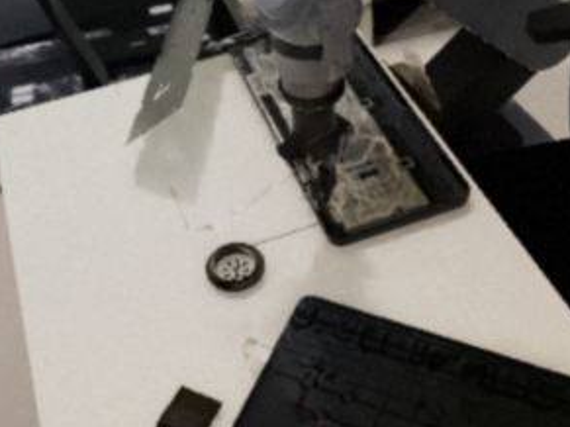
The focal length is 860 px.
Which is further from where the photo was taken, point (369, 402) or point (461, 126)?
point (461, 126)

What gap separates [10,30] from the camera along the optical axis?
232.2 centimetres

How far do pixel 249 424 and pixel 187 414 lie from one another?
0.067 m

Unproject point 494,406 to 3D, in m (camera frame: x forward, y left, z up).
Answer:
(0.903, -0.218, -0.200)

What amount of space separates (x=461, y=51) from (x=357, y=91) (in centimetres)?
50.6

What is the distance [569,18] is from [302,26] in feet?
2.352

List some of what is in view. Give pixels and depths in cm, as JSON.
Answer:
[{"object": "black paintbrush", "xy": [185, 420], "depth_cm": 91.8}, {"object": "thin rectangular sheet", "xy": [189, 30], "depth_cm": 127.3}, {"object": "black keyboard casing", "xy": [384, 110], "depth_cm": 122.7}]

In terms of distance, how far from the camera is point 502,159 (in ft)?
5.037

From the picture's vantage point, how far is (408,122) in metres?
1.206

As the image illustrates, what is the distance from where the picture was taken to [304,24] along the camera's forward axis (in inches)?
32.38

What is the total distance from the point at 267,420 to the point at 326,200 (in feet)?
0.951

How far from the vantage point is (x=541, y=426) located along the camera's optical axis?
883 mm

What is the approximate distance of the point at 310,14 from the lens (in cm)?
81.3

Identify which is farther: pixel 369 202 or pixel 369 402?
pixel 369 202

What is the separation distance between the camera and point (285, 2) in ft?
2.660

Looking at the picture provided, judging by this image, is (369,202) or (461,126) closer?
(369,202)

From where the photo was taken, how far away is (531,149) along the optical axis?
1.546 metres

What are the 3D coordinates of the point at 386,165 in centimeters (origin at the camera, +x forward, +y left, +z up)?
(114.5, -13.6, 6.4)
